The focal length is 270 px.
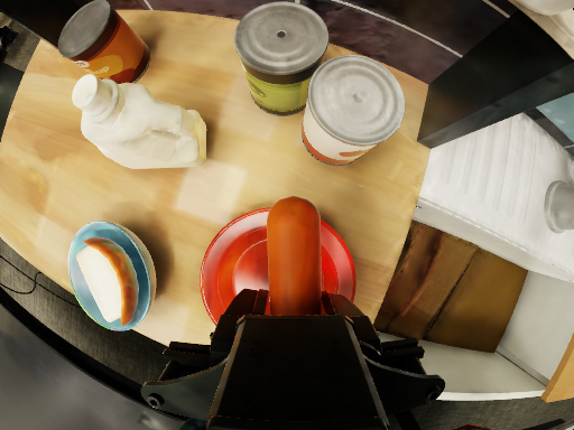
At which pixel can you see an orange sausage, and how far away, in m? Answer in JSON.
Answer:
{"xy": [297, 296], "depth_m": 0.112}

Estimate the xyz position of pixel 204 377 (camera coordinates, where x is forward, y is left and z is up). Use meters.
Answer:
(0.066, 0.024, -0.047)

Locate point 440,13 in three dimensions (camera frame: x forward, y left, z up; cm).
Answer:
(9.6, -7.7, 10.2)

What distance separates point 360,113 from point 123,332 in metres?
0.96

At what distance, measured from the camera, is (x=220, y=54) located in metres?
0.16

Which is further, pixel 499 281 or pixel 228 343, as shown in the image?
pixel 499 281

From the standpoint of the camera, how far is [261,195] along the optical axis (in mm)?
168

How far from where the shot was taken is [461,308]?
30.8 cm

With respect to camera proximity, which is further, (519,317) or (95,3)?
(519,317)

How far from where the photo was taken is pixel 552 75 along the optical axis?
5.2 cm

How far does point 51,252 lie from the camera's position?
17.0 centimetres

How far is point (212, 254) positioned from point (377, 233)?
0.10 metres

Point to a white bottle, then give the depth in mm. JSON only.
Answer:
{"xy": [136, 132], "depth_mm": 99}

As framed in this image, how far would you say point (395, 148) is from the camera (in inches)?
6.55

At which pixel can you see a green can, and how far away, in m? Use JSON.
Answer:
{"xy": [264, 38], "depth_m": 0.105}

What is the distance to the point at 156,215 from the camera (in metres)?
0.17

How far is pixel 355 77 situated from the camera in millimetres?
106

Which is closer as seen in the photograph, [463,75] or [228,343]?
[228,343]

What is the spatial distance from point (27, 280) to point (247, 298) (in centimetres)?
124.7

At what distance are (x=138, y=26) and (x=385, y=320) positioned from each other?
40.4cm
